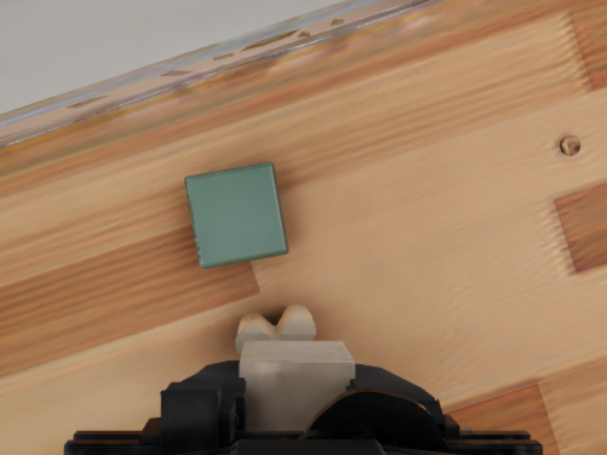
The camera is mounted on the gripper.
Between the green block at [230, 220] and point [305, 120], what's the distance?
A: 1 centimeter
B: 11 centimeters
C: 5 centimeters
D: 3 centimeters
C
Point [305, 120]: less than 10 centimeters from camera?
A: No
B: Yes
A
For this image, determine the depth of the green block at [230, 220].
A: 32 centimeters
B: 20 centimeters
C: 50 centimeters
B
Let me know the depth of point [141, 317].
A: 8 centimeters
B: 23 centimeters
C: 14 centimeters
B
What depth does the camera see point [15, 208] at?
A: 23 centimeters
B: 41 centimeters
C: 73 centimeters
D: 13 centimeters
A
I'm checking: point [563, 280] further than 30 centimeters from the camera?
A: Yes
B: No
B
